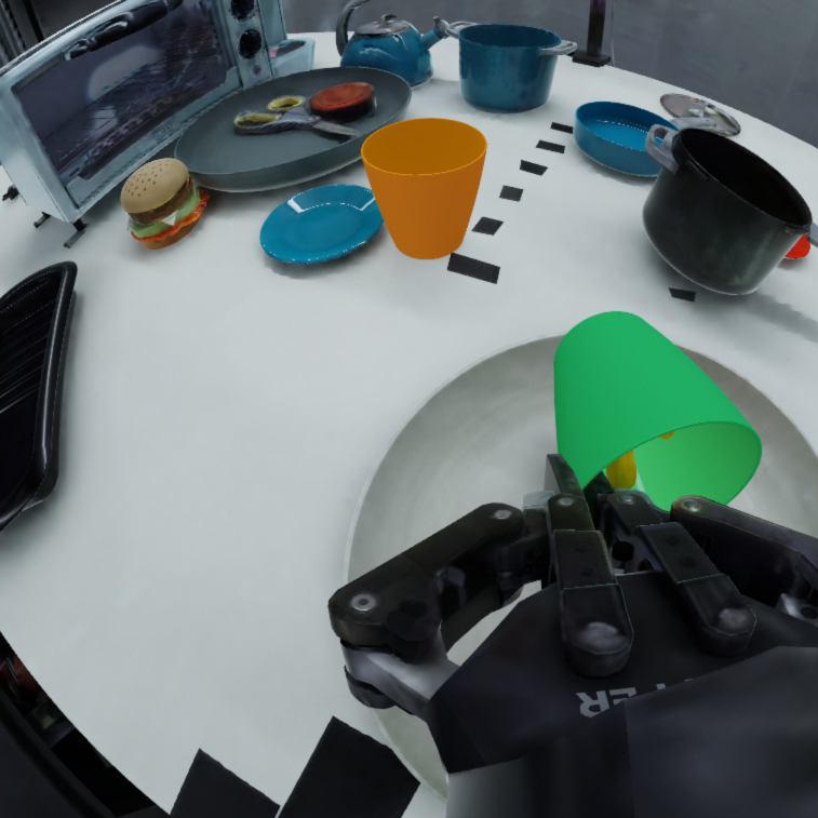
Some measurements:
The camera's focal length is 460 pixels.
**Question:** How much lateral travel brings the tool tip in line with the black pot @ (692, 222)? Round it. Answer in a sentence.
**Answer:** It comes to 10 centimetres right.

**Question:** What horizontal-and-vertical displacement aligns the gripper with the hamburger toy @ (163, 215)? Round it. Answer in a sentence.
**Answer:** Correction is 29 centimetres left and 14 centimetres up.

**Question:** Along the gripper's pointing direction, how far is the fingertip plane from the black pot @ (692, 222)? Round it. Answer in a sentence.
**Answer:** The black pot @ (692, 222) is 12 centimetres ahead.

